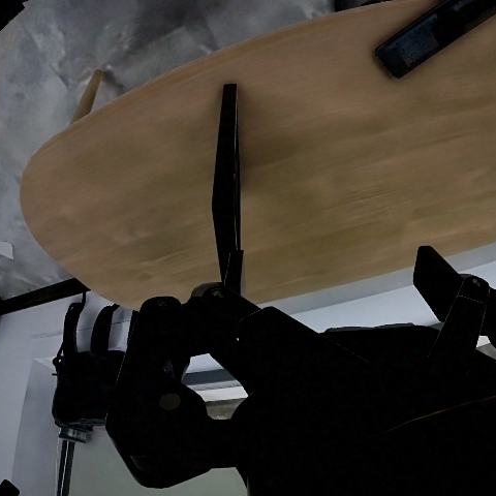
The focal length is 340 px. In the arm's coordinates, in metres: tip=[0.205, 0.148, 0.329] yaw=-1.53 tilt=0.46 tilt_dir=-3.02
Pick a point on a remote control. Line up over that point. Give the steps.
Remote control: pixel (407, 47)
Spot straight below the gripper: (282, 71)
Offset right in the image ≈ 0.137 m
Offset up in the image ≈ 0.040 m
Image right, in the arm's axes = (cos(yaw), sin(yaw)) = (cos(-1.53), sin(-1.53)) = (0.041, -0.999)
Image up, in the arm's axes = (-sin(yaw), cos(yaw)) = (0.999, 0.041)
Move = offset right · image right + offset up · image up = 0.137 · (0.041, -0.999) + 0.040 · (0.999, 0.041) = (0.046, -0.135) m
Target = tip + move = (0.205, 0.148) + (0.046, -0.135) = (0.251, 0.013) m
Distance to move = √(0.046² + (-0.135)²) = 0.143 m
Lined up already (within 0.02 m)? 0.143 ≥ 0.02, so no
